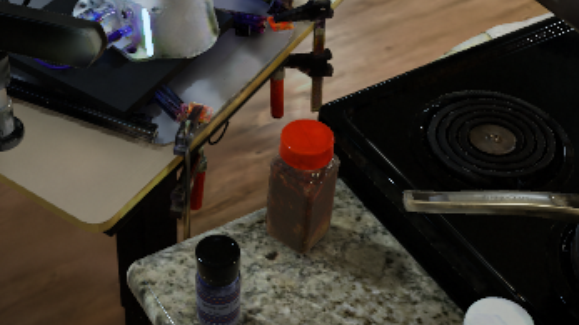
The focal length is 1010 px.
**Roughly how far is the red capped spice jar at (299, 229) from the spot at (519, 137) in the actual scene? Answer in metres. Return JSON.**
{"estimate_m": 0.29}

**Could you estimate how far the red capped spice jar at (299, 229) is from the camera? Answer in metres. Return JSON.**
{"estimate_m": 1.10}

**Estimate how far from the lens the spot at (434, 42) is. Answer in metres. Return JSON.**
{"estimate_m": 2.81}

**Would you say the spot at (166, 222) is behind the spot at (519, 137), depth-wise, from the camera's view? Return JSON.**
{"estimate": true}

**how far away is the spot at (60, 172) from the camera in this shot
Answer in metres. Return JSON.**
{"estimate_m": 1.33}

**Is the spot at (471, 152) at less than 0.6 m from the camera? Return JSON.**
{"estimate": false}

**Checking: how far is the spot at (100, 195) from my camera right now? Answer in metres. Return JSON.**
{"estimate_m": 1.30}

